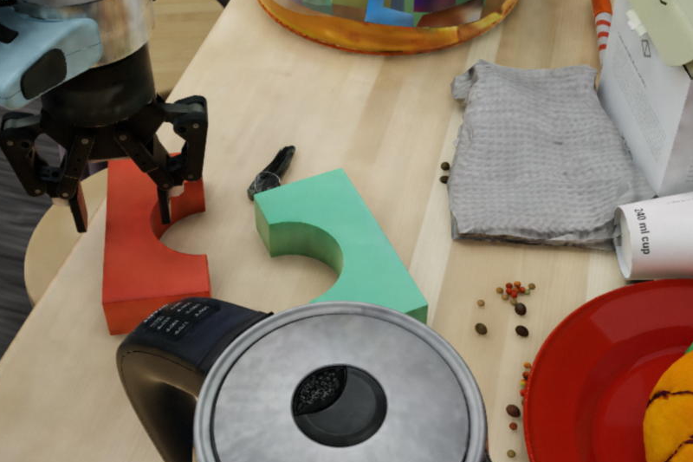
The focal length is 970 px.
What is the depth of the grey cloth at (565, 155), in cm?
77.0
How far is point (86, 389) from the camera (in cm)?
65.9
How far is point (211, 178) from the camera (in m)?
0.816
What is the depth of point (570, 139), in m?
0.808
